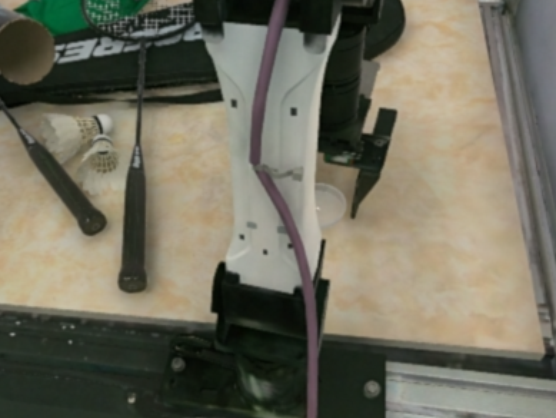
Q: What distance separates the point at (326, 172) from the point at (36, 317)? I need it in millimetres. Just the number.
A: 380
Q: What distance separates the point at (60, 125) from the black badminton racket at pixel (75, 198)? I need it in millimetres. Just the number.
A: 109
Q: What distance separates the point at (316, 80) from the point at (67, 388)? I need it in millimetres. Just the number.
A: 402
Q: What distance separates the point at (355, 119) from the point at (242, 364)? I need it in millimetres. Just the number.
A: 286
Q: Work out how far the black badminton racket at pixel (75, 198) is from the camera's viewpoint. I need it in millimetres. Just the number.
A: 671
